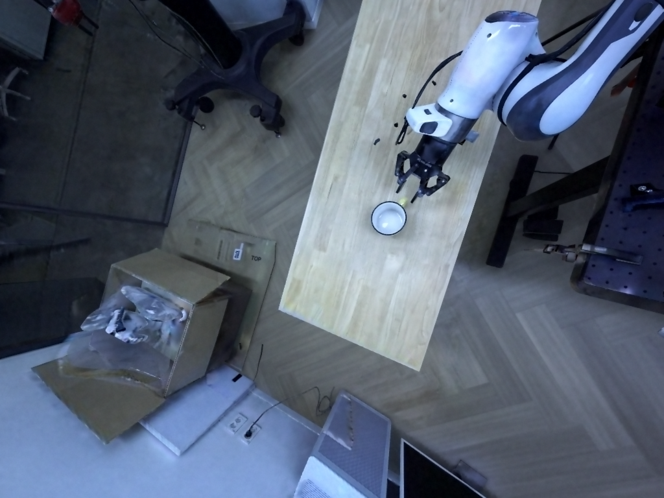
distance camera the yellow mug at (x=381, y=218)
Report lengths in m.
around 0.68 m
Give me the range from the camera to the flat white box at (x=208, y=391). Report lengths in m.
around 1.44 m
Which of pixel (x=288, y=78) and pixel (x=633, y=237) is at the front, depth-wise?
pixel (x=633, y=237)
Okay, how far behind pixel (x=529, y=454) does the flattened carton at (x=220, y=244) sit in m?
around 0.64 m
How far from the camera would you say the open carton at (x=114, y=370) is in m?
around 1.33 m
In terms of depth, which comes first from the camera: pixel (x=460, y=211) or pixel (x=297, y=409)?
pixel (x=460, y=211)
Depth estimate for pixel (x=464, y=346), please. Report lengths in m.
around 1.22 m
